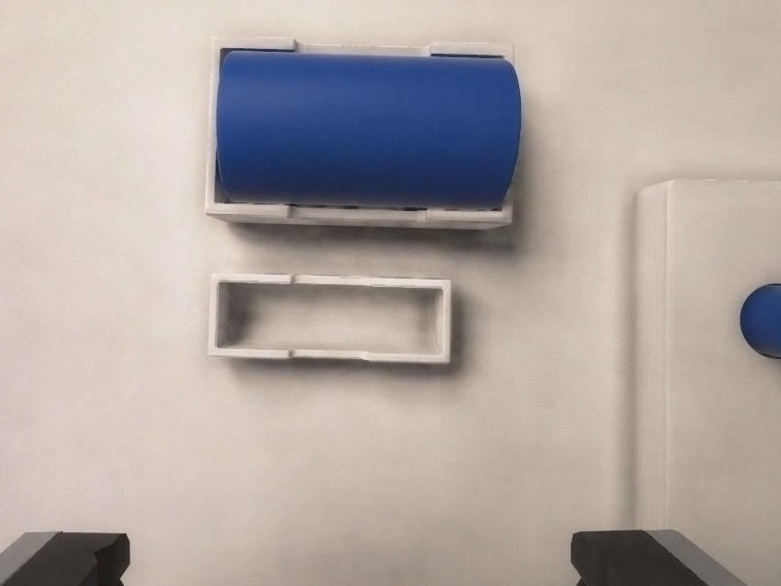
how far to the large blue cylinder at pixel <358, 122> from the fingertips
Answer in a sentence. The fingertips are 76 mm from the large blue cylinder at pixel <358, 122>.
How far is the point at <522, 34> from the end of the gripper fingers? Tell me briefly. About 125 mm straight-line.
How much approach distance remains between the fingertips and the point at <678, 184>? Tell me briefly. 32 mm from the fingertips.
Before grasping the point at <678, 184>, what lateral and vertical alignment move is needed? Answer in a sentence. 75 mm to the right and 66 mm up should do it.
